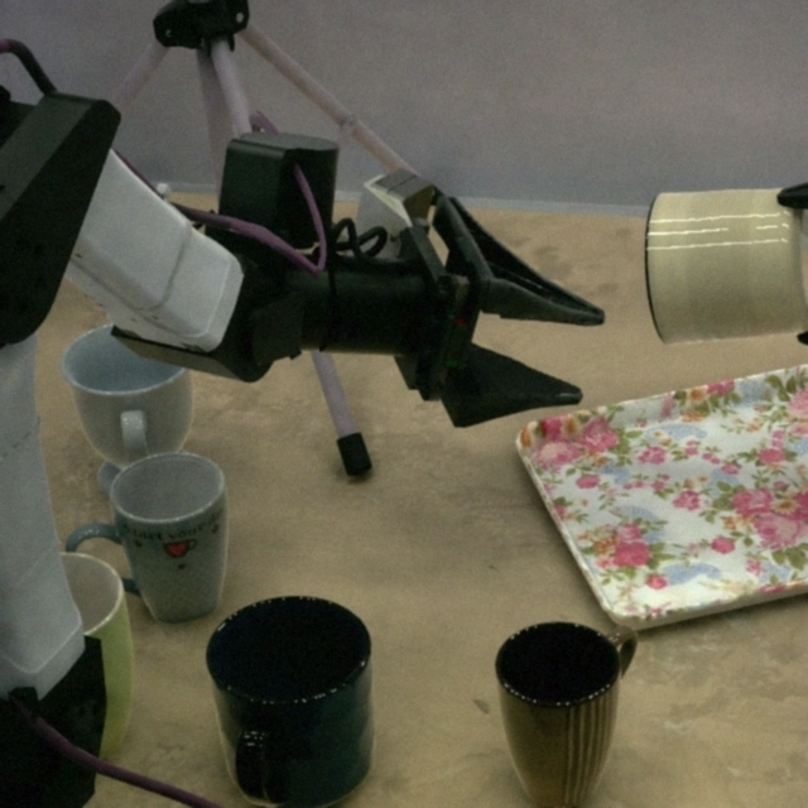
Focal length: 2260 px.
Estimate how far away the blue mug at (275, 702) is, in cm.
121.5
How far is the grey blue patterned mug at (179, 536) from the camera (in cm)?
136.9
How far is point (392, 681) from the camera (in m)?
1.326
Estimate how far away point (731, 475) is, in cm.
146.1
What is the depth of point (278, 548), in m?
1.435
